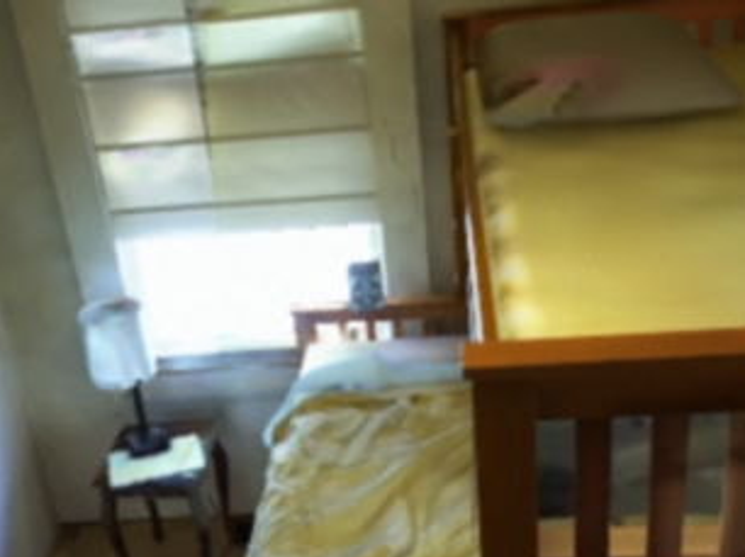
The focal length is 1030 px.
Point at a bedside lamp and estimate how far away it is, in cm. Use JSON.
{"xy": [110, 363], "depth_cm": 333.4}
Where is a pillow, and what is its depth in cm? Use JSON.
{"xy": [510, 74], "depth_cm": 245.8}
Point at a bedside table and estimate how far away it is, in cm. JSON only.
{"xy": [127, 468], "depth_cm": 346.1}
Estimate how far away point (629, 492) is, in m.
1.467
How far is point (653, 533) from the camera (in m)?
1.299
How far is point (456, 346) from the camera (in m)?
3.404
